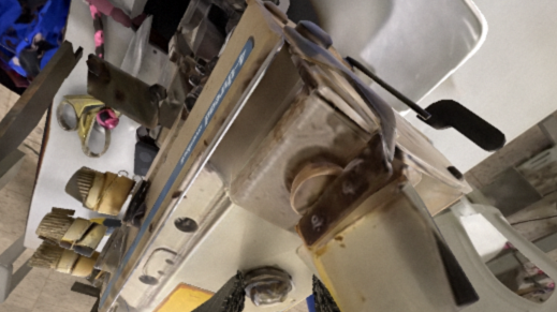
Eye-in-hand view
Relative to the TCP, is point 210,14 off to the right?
No.
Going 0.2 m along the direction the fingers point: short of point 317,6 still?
No.
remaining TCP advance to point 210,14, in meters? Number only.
0.075
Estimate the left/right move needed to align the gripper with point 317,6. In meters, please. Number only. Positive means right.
0.025
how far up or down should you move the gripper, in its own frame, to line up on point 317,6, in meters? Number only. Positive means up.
0.149
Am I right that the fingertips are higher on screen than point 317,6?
No.
